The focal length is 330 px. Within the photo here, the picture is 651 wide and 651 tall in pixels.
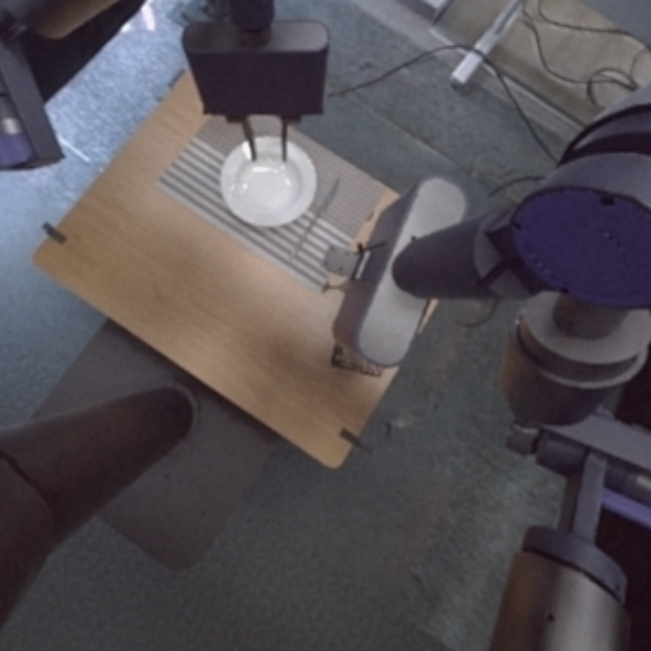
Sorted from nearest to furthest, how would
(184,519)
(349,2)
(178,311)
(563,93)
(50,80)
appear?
(178,311), (184,519), (50,80), (349,2), (563,93)

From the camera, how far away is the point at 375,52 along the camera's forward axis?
58.68 inches

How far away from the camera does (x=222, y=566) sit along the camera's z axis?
1.236 metres

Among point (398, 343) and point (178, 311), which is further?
point (178, 311)

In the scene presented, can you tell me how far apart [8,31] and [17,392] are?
134.4 centimetres

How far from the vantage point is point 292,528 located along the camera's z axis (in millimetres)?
1281

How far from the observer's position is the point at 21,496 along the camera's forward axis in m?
0.260

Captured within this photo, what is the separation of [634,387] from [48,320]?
2.301 m

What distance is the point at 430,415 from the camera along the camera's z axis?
1.390 m

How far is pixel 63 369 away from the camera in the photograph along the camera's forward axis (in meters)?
1.197

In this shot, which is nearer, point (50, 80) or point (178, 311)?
point (178, 311)

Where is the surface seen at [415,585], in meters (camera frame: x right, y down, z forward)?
(0.311, 0.938, 1.331)

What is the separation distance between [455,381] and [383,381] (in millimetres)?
788

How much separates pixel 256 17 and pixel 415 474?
1426mm

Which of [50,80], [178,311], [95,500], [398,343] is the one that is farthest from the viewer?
[50,80]

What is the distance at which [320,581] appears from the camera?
1283 millimetres

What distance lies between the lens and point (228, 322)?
69.9 cm

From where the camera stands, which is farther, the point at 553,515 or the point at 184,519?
the point at 553,515

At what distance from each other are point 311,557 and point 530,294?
1413 millimetres

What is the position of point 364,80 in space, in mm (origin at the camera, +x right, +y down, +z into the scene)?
(166, -1146, 1470)

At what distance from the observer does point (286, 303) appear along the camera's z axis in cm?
72.0

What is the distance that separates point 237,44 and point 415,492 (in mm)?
1450

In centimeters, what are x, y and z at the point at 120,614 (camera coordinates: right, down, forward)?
(-73.2, 99.9, 117.4)
